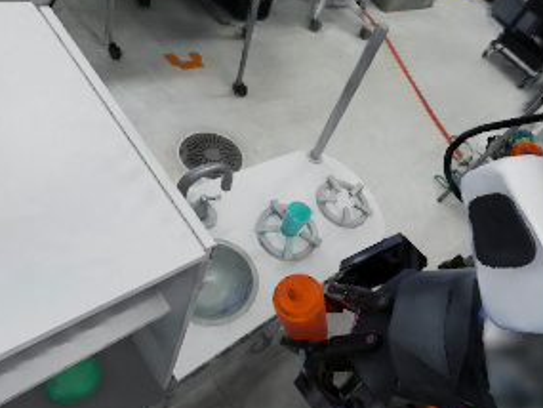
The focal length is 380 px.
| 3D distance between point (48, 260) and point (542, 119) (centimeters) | 29.9 |
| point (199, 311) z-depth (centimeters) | 70.3 |
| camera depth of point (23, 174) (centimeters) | 28.7 |
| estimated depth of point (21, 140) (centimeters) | 30.3 |
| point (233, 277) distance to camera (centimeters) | 74.7 |
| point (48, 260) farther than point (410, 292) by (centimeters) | 6.1 |
